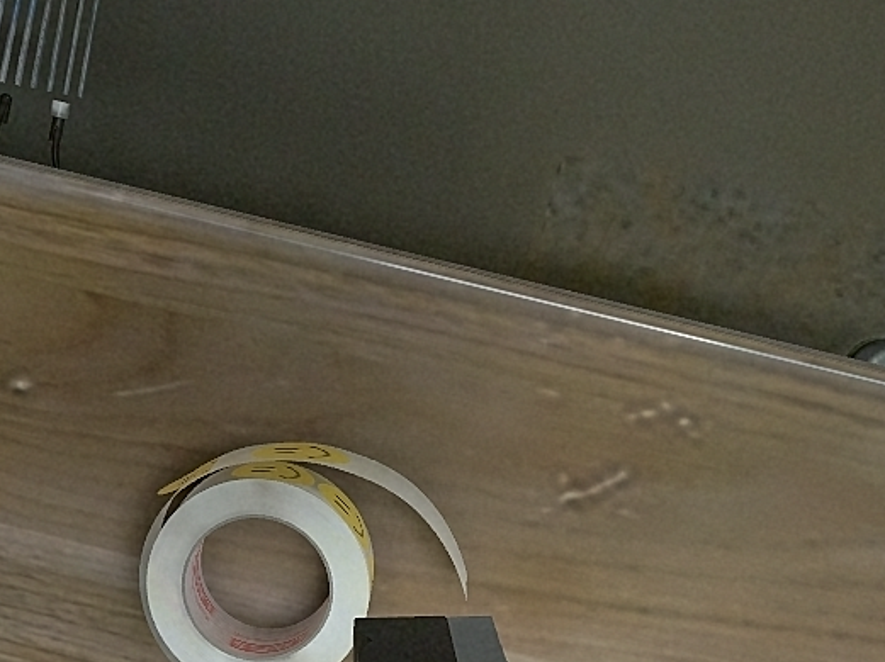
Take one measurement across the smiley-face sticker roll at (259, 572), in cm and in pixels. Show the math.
Actual size ≈ 8.9 cm
Endpoints: (151, 632), (416, 487)
Apparent size = sqrt((416 - 151)^2 + (632 - 487)^2) = 302 px
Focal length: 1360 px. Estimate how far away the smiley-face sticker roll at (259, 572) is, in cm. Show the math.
Distance = focal length * actual size / apparent size = 1360 * 8.9 / 302 = 40.1 cm
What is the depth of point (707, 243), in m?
1.229
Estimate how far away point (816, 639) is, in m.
0.408
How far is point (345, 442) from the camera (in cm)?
41.1
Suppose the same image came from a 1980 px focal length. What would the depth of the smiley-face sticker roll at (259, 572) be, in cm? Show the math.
Distance = focal length * actual size / apparent size = 1980 * 8.9 / 302 = 58.4 cm
